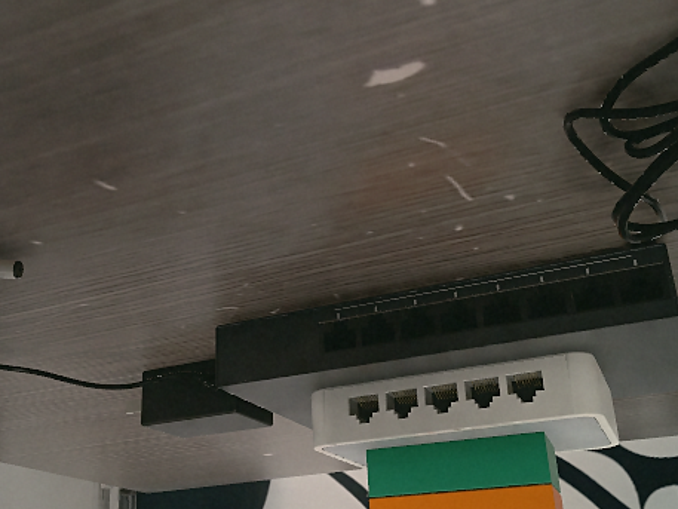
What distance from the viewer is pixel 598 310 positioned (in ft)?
0.850

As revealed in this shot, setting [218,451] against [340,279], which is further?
[218,451]

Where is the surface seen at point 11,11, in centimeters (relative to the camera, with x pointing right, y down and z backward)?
(-6.0, -4.4, -14.8)

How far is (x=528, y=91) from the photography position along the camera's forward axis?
184 mm

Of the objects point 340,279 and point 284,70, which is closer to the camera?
point 284,70

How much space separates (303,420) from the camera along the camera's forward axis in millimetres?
356

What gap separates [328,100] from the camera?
0.596ft

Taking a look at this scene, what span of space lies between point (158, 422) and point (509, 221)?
0.607ft

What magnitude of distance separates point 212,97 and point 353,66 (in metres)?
0.031

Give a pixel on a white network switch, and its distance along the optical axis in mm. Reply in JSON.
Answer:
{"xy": [469, 402], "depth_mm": 280}

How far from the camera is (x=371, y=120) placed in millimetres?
190

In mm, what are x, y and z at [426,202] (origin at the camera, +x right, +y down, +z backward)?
(24, -14, -230)

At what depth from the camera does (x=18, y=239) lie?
23.5 centimetres

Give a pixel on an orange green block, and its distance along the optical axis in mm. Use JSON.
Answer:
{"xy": [422, 477], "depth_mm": 294}

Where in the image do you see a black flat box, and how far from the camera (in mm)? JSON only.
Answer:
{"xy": [542, 316], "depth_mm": 275}

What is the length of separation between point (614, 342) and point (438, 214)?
7.9 centimetres

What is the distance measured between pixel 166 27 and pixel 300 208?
0.268 ft

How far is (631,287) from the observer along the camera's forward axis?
0.268 metres

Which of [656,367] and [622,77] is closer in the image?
[622,77]

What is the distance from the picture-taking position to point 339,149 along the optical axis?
20.1cm
